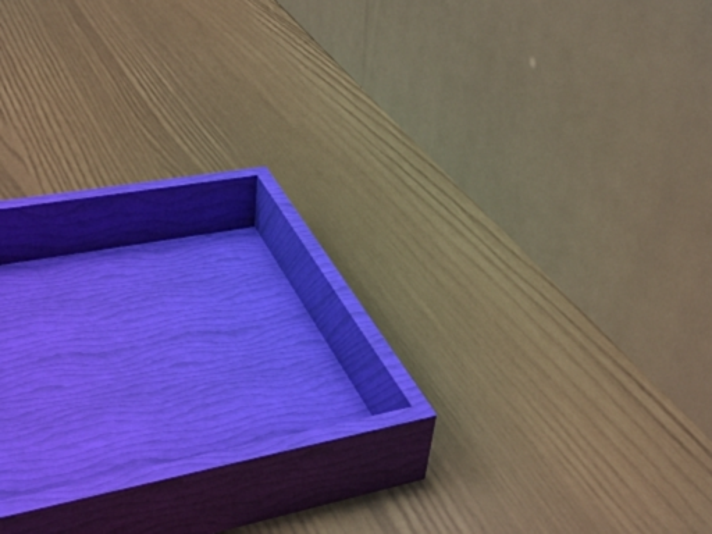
Guess how far point column 331, row 387 is from the lens.
20.9 inches
Estimate the camera's range to point column 52, row 98.
29.7 inches
closer one? point column 157, row 467 / point column 306, row 230
Point column 157, row 467
Please determine how far apart point column 252, row 309 and point column 306, row 230 are.
2.0 inches
how far point column 157, row 467 from point column 52, row 98
15.8 inches
